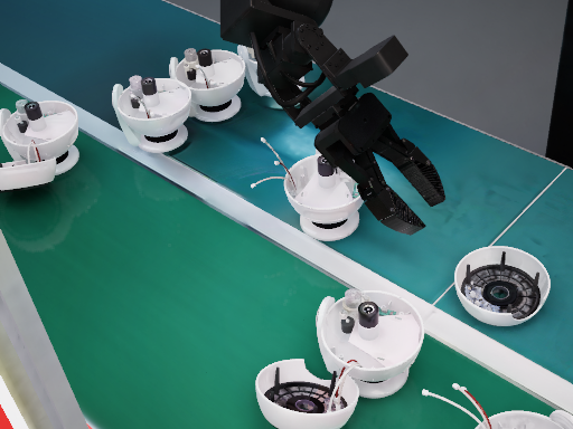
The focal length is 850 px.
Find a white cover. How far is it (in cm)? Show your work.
Pixel: (31, 175)
Opposite edges: (26, 162), (29, 188)
Size in the image = √((29 − 26)² + (188 − 162)²) = 26 px
Physical size ≈ 4.2 cm
Depth = focal length × physical size / size in the image = 850 × 4.2 / 26 = 137.3 cm
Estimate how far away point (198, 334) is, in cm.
111.7
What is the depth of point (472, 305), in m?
1.06
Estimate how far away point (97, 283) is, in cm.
120.2
